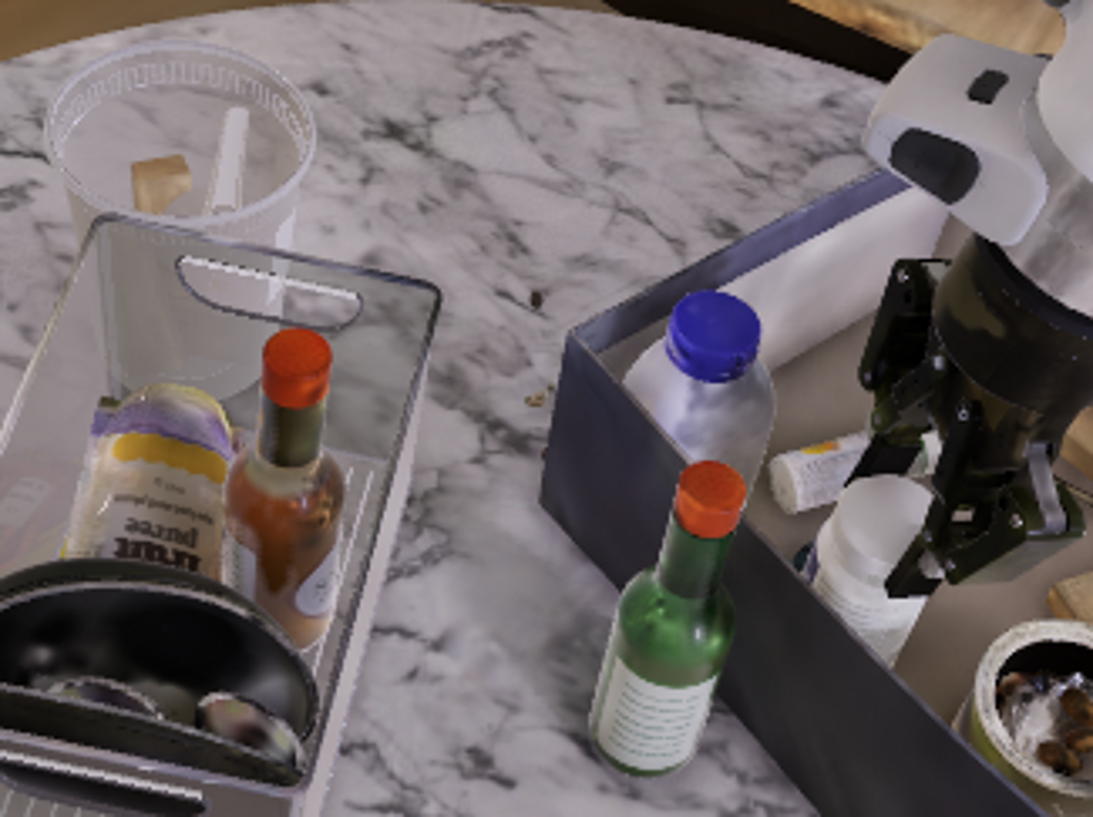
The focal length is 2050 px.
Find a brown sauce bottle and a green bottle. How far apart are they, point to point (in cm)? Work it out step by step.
Brown sauce bottle: at (297, 563), depth ≈ 83.1 cm
Green bottle: at (670, 630), depth ≈ 80.4 cm
Offset across the image ≈ 15.3 cm
Depth offset = 83.1 − 80.4 = 2.7 cm
Distance = √(offset across the image² + depth offset²) = √(15.3² + 2.7²) = 15.5 cm
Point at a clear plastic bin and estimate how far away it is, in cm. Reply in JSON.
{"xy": [28, 492], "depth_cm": 83.9}
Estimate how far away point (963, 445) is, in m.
0.769
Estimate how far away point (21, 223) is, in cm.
103.4
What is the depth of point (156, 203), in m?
0.965
